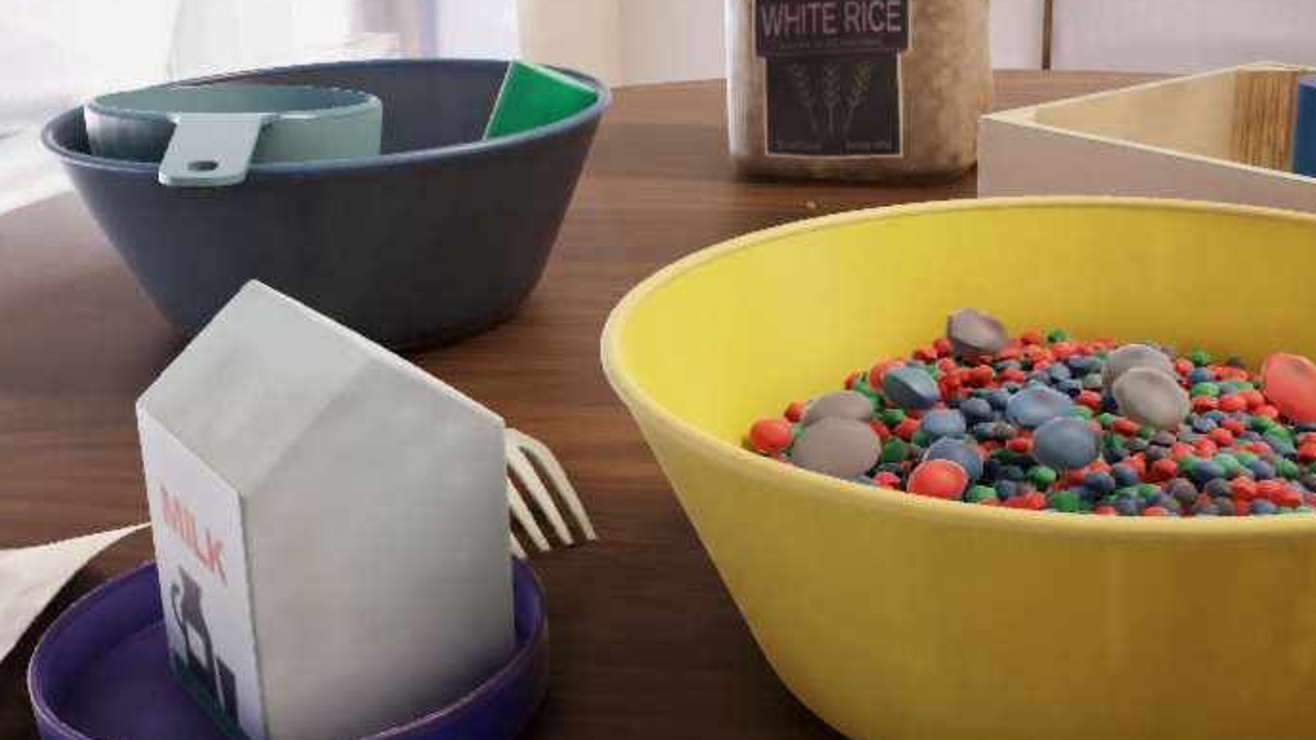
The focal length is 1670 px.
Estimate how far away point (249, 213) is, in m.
0.455
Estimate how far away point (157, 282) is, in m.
0.492
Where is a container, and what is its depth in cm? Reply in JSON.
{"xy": [381, 532], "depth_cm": 28.0}
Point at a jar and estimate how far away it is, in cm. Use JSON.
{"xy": [880, 73], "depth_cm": 66.2}
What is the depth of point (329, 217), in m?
0.458
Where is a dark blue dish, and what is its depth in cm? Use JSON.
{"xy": [125, 695], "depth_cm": 31.5}
